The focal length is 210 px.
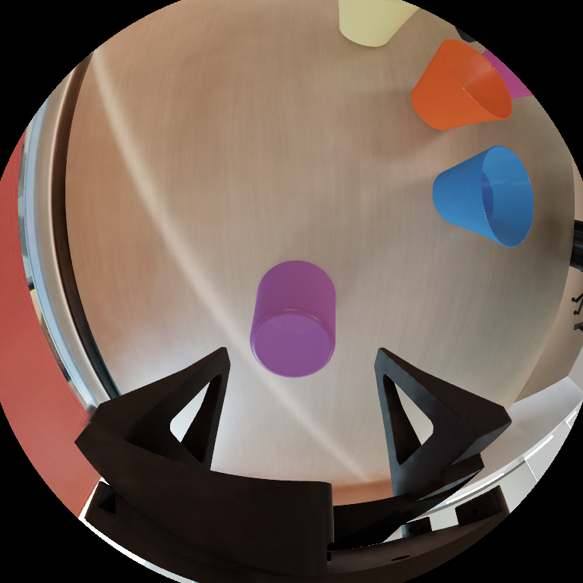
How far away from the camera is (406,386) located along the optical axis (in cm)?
7.3

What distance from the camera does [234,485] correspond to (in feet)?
0.10

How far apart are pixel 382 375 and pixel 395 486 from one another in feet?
0.20

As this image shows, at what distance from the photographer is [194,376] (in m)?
0.07

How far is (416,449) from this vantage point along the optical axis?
2.75 inches

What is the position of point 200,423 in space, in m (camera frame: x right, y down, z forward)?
(-0.044, 0.064, 0.084)

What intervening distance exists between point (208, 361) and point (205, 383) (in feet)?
0.03

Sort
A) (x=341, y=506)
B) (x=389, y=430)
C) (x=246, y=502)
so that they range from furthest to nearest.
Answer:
(x=389, y=430)
(x=341, y=506)
(x=246, y=502)

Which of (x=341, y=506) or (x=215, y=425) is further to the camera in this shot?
(x=215, y=425)

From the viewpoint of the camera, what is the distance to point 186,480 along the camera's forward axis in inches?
1.16

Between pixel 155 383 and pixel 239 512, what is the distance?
5.6 centimetres

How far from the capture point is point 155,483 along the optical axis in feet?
0.09

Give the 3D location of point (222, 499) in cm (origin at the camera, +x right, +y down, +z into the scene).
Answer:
(-1.4, 4.2, 2.7)

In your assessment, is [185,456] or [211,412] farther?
[211,412]

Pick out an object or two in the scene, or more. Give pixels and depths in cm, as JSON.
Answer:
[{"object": "purple plastic cup", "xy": [280, 339], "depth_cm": 13.2}, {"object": "orange-red plastic cup", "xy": [431, 93], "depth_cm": 9.5}, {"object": "blue plastic cup", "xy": [497, 188], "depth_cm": 11.8}]

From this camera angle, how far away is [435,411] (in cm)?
5.1

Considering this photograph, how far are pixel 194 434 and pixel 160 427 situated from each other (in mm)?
40

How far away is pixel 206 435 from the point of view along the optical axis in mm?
80
